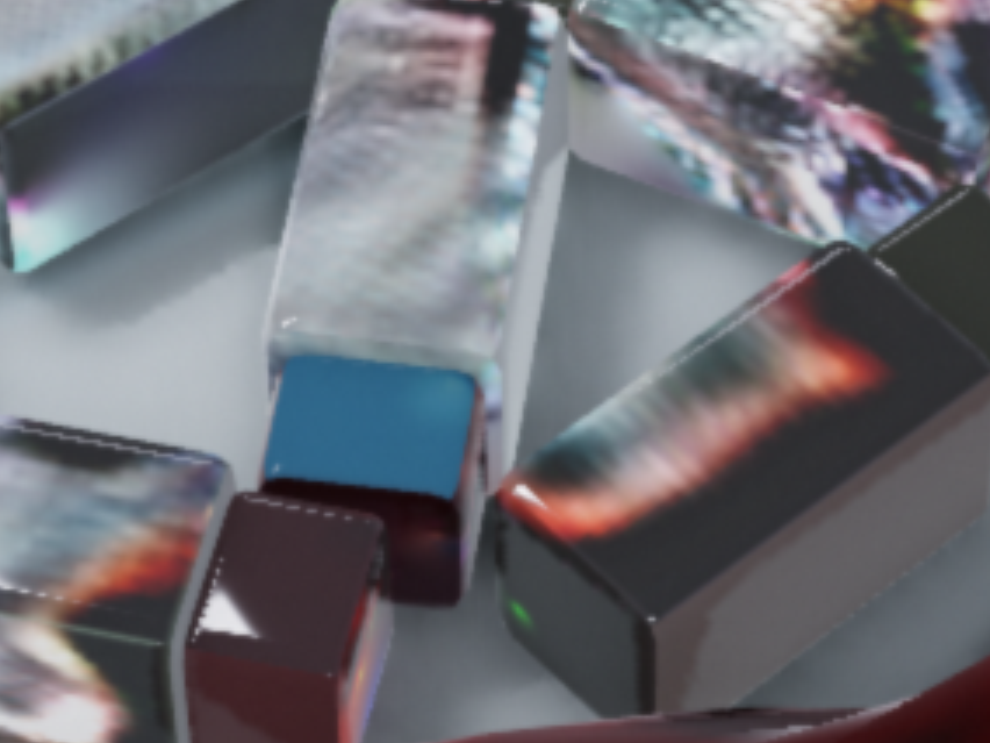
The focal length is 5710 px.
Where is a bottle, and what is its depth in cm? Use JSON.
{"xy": [726, 566], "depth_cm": 83.3}
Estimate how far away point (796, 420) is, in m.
0.848
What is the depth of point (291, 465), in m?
0.849
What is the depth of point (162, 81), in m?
0.903
